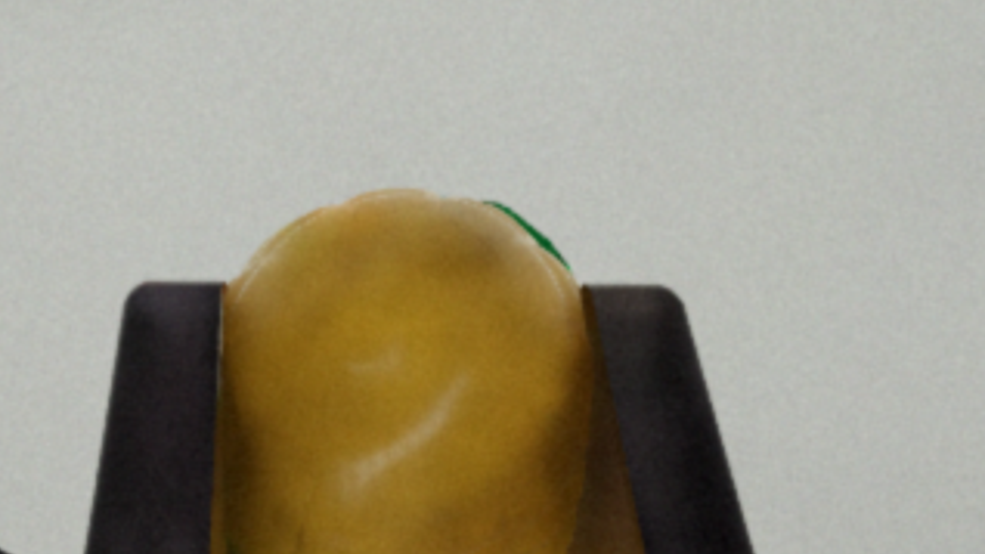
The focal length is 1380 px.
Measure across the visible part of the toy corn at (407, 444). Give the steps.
Physical span ≈ 2.4 cm
Opposite edges: (223, 447), (588, 442)
Apparent span = √((588 - 223)² + (447 - 442)²) = 365 px
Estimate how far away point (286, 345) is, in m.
0.083
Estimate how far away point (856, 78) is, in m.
0.268
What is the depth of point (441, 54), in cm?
27.3
